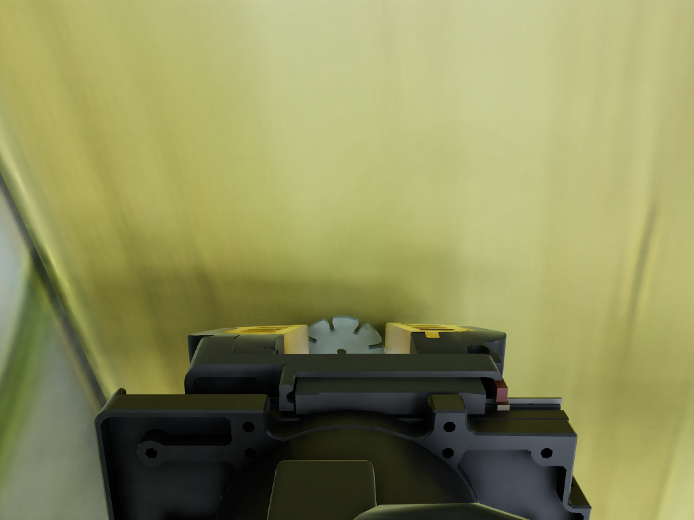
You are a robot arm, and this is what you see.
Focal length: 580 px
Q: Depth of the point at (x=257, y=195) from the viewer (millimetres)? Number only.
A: 190
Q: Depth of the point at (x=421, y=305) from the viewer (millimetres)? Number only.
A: 213
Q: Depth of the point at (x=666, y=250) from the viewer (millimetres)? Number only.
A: 200
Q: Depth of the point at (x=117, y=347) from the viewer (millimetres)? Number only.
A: 224
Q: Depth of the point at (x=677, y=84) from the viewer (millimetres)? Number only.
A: 171
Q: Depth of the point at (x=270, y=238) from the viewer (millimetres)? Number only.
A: 199
